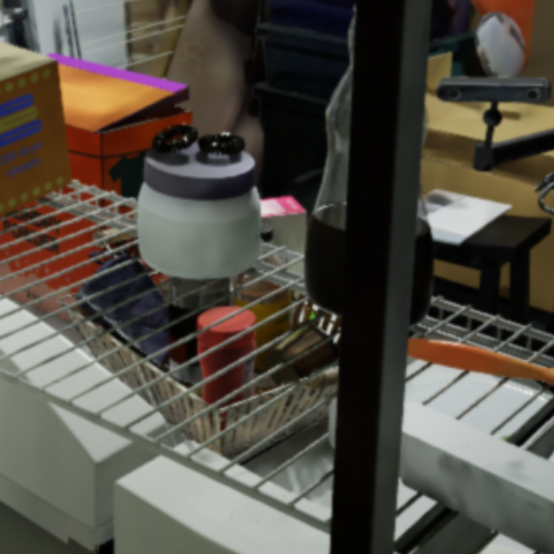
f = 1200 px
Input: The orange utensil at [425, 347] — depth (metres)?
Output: 0.827 m
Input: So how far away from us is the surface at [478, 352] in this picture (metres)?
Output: 0.818 m
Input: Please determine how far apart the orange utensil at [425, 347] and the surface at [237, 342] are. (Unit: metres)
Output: 0.434 m
